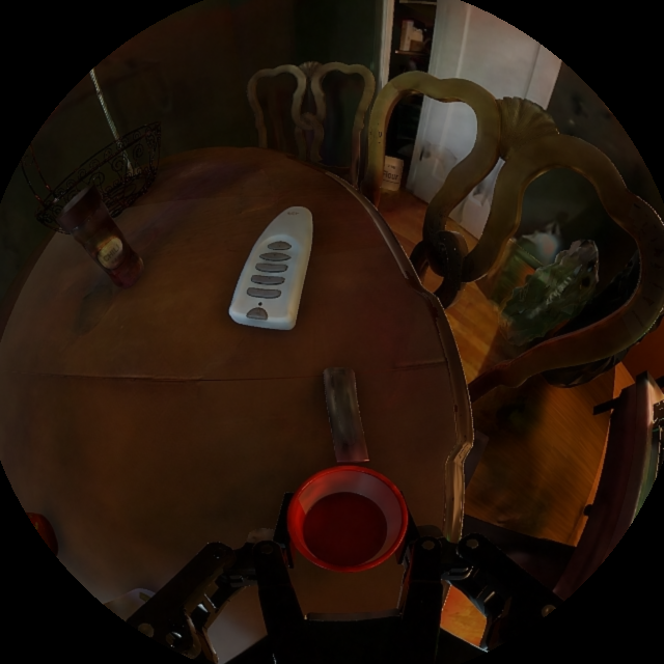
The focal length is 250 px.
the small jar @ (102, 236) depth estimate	14.2 cm
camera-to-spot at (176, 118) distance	79.1 cm
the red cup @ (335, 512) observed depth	11.0 cm
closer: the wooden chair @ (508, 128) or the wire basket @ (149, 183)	The wooden chair
